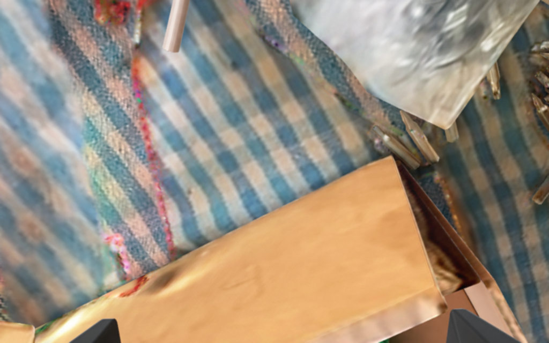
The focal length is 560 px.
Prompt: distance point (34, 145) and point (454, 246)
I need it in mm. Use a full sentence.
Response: The real-world distance between point (34, 145) and point (454, 246) is approximately 153 millimetres.

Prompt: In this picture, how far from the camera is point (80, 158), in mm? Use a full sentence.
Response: Point (80, 158) lies at roughly 213 millimetres from the camera.

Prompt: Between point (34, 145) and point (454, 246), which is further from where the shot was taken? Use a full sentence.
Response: Seen from the camera, of point (454, 246) and point (34, 145) the further one is point (34, 145).

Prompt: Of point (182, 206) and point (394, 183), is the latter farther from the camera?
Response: No.

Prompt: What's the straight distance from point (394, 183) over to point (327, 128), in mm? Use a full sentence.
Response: The straight-line distance between point (394, 183) and point (327, 128) is 36 millimetres.

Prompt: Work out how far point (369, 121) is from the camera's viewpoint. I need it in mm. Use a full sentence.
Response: Seen from the camera, point (369, 121) lies at a depth of 209 millimetres.

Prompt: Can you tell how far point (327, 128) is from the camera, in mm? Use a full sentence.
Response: Point (327, 128) sits 211 millimetres from the camera.

